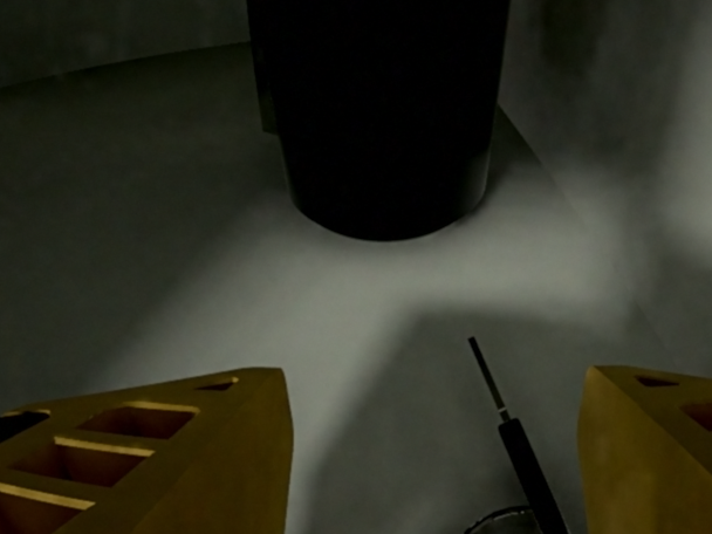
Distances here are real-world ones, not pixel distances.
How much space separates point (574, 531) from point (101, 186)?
194 millimetres

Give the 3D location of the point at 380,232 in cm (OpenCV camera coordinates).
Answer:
(0.7, -1.0, 16.4)

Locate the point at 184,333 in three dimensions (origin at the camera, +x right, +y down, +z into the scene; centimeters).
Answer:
(-4.6, 1.8, 14.9)

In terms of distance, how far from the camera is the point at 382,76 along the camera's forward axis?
0.425 feet

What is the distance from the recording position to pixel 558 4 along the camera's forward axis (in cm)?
16.5

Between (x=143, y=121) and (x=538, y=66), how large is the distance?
171mm

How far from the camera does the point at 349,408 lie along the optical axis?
0.422 feet

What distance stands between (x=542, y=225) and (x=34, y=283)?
0.16 meters

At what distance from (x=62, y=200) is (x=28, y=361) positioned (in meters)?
0.08

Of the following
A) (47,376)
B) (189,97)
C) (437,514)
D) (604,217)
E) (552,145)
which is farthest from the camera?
(189,97)

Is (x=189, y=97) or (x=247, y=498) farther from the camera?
(x=189, y=97)

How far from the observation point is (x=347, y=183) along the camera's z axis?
0.15 m

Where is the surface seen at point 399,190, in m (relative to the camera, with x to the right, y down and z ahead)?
(0.012, -0.021, 0.153)

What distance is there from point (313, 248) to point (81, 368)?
7.6 cm

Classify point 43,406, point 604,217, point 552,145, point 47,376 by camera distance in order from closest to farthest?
point 43,406, point 47,376, point 604,217, point 552,145

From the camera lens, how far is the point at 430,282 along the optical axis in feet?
0.52

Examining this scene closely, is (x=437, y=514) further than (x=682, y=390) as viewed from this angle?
Yes

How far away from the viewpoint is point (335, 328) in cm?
14.7

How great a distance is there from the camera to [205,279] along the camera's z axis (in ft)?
0.54

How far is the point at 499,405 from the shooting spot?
0.356 feet

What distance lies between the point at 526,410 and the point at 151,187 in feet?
0.50

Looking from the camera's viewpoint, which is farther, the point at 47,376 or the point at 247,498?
the point at 47,376

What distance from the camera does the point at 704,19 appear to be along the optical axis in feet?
0.32
